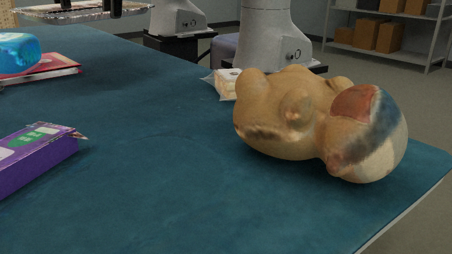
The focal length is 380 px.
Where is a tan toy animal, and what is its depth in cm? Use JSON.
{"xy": [334, 134], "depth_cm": 42.1}
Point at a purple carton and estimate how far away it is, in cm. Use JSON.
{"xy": [34, 147], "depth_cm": 45.4}
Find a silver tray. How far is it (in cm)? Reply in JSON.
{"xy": [53, 17], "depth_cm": 67.7}
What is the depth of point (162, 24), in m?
1.221
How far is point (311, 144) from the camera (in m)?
0.450
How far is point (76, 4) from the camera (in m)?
0.879
